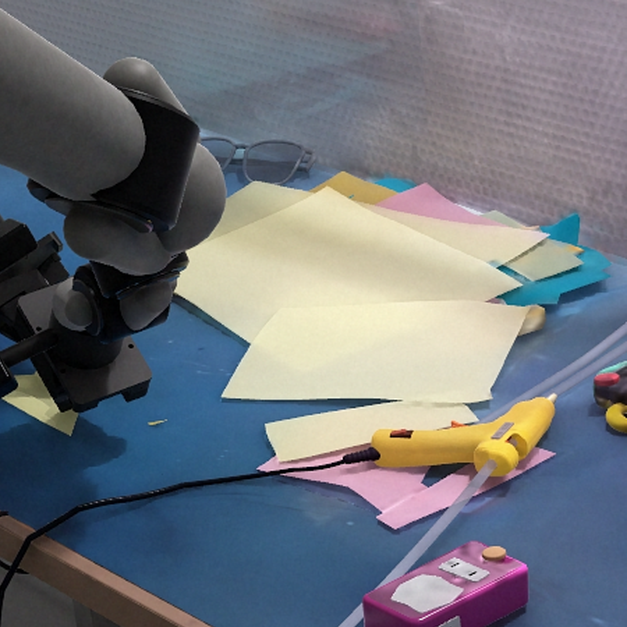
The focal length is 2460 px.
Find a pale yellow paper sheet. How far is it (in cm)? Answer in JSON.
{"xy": [357, 424], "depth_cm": 182.3}
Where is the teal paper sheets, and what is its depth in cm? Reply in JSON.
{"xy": [562, 280], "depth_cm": 199.8}
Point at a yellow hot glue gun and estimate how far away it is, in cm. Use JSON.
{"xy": [523, 428], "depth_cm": 173.7}
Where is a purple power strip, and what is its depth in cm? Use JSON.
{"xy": [452, 578], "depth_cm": 155.6}
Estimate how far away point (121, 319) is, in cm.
171.0
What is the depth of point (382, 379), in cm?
188.1
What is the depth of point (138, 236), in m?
1.418
